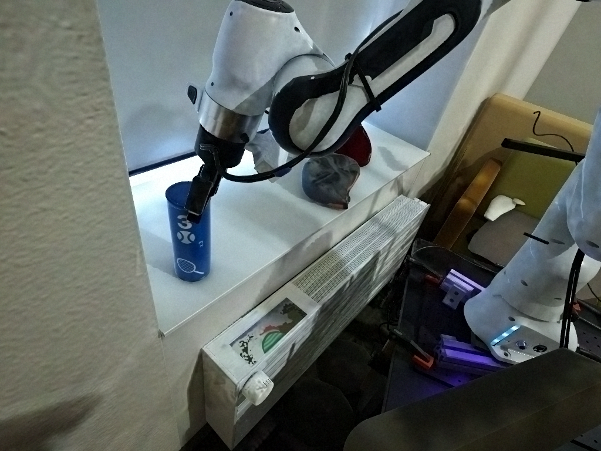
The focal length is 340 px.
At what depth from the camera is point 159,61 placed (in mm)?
780

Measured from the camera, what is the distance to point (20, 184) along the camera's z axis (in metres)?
0.318

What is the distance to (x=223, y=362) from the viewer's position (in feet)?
2.504

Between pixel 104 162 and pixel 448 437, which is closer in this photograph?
pixel 448 437

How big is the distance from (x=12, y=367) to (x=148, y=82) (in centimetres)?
63.1

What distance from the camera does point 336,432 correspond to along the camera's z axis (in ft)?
3.701

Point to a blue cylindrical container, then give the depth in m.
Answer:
[195,266], 0.676 m

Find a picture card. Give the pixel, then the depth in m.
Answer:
(259, 336), 0.825 m

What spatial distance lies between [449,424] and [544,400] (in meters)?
0.056

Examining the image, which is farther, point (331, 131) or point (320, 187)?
point (320, 187)

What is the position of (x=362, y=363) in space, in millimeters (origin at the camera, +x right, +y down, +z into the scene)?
(239, 531, 1296)

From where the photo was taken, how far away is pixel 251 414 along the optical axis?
0.958 metres

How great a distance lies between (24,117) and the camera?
0.959 feet

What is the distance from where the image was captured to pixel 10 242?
33.9 centimetres

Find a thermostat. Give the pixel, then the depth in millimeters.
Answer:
[257,385], 748 millimeters

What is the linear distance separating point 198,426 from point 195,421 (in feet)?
0.200

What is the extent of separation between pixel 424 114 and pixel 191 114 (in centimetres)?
92.2

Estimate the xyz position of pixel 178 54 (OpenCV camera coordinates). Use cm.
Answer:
(-29.3, -40.9, 80.4)

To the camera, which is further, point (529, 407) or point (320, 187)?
point (320, 187)

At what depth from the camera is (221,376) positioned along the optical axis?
76.9 centimetres
